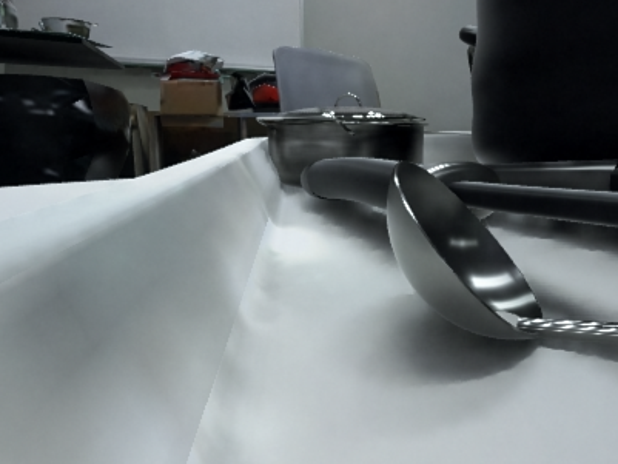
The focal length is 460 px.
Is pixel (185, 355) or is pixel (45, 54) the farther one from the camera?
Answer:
pixel (45, 54)
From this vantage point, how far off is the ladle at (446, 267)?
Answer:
5.7 cm
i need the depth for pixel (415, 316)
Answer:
7.8 cm
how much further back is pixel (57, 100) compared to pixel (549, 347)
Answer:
112.9 cm
